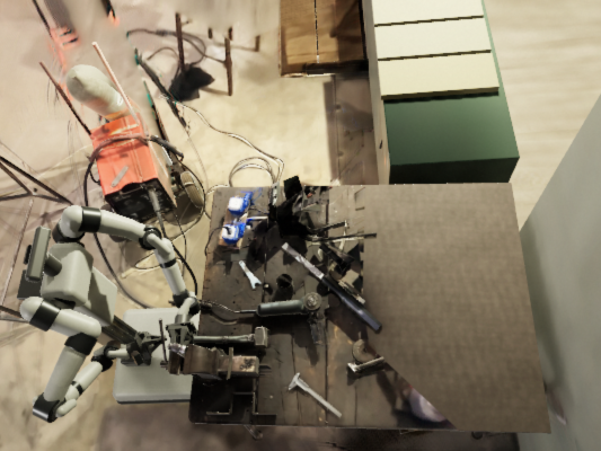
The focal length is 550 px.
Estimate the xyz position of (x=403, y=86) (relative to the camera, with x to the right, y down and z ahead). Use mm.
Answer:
(490, -664, 2625)

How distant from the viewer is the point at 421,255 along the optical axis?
7.319 feet

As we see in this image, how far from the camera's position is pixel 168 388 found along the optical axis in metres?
2.76

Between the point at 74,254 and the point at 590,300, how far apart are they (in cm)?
169.4

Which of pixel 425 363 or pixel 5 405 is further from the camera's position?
pixel 5 405

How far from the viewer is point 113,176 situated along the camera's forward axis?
2.81m

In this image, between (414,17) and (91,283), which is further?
(414,17)

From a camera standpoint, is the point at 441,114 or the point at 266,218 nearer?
the point at 266,218

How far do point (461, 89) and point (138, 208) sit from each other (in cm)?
176.0

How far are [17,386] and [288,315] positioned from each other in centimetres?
182.3

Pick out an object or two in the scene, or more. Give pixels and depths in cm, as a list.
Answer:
- bench vise (203, 364): 198.6 cm
- silver caliper (321, 401): 201.5 cm
- twin power socket (232, 240): 229.7 cm
- hammer (257, 336): 210.8 cm

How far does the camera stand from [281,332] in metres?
2.15

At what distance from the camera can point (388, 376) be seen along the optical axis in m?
2.04

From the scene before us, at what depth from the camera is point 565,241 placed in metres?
1.95

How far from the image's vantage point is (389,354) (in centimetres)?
206.9

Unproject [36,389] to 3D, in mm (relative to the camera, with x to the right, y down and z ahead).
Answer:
(-1444, 898, 3031)

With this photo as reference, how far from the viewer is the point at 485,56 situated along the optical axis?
2652 mm

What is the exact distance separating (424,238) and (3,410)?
2.43 m
